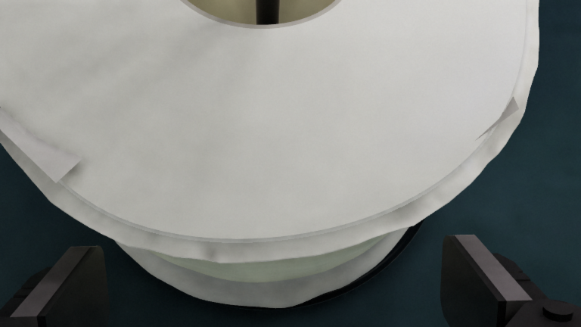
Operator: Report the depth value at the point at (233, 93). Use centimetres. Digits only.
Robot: 11.4
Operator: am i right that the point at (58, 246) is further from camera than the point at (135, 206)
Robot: yes
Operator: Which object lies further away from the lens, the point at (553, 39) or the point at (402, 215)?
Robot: point at (553, 39)
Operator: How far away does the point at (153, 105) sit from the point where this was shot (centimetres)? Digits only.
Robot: 11.3
